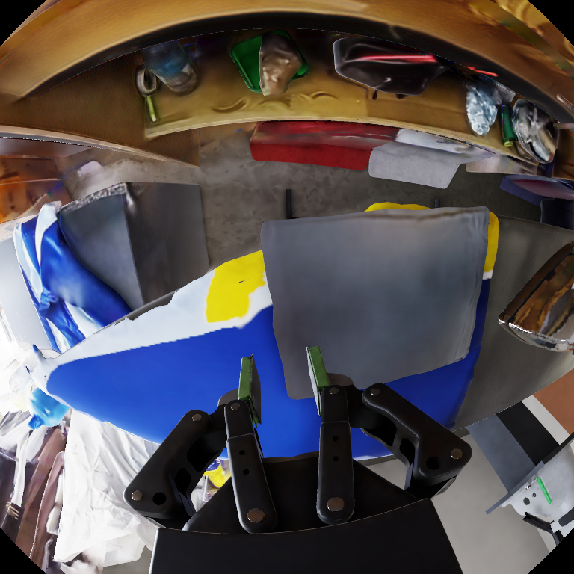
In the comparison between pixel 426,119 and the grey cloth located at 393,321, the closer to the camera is the grey cloth located at 393,321.
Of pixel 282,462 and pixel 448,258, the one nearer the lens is pixel 282,462.
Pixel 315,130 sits 596 millimeters from the camera.
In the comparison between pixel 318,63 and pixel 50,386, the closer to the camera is pixel 50,386.
